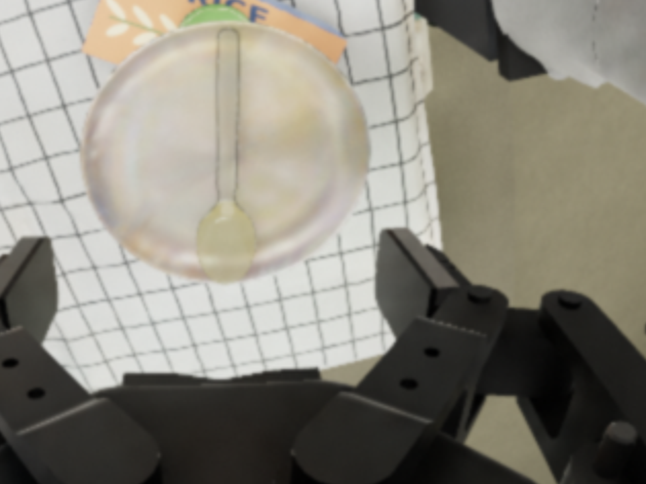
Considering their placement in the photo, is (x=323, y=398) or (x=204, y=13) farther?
(x=204, y=13)

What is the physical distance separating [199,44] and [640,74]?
0.937ft

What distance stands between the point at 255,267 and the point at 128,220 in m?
0.072

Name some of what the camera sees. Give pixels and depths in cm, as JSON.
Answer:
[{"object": "spoon", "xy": [218, 232], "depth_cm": 28.8}]

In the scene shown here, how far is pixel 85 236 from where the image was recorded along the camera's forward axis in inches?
22.13

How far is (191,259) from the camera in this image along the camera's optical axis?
29.6cm

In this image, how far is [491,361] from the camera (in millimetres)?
109

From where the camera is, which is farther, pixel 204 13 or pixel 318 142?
pixel 204 13

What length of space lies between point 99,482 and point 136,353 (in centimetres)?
66.2

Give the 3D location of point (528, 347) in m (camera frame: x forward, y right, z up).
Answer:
(0.107, 0.040, -0.021)

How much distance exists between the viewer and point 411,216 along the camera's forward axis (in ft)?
2.024

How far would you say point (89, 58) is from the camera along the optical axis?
1.510ft

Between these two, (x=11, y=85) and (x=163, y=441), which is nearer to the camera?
(x=163, y=441)

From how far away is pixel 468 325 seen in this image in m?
0.101

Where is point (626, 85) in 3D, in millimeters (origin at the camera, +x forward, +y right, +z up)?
(362, 222, 102)

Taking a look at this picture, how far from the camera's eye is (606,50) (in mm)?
362

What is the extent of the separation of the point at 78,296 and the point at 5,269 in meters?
0.540

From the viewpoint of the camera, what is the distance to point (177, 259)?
0.962 feet
